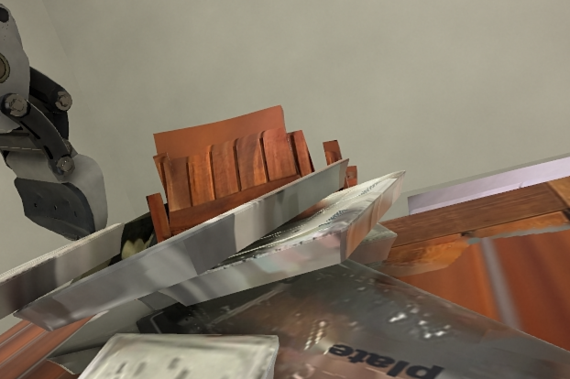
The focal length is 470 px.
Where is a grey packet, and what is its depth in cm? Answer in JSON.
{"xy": [150, 269], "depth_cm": 12.7}
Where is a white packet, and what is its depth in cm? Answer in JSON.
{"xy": [7, 297], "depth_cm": 15.8}
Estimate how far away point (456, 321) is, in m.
0.132
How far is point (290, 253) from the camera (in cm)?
14.8
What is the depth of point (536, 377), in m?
0.107
